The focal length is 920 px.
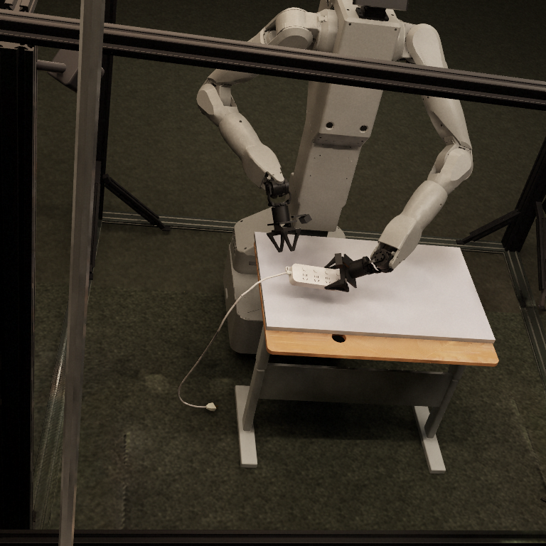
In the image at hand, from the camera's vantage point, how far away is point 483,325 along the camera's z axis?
3218mm

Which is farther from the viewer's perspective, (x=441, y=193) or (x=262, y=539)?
(x=441, y=193)

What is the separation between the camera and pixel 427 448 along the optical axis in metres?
3.566

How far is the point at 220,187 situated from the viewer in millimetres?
4693

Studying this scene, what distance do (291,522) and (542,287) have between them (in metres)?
1.818

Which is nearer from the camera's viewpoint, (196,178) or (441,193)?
(441,193)

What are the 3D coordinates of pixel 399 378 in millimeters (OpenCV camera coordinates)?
(463, 386, 3367)

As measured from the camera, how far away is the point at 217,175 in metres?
4.771

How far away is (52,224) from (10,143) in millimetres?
2663

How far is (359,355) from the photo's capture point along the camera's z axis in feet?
9.918

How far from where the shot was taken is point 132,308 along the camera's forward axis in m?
3.910

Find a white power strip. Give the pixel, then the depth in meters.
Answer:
(295, 271), 3.068 meters

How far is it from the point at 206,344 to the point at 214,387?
0.240m

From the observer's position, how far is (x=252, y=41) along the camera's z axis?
10.107ft

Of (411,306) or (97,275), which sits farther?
(97,275)

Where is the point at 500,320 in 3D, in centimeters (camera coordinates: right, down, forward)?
(105.6, 22.2, 427.1)

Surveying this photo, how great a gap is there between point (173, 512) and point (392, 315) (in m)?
1.019

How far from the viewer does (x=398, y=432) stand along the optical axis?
363.9cm
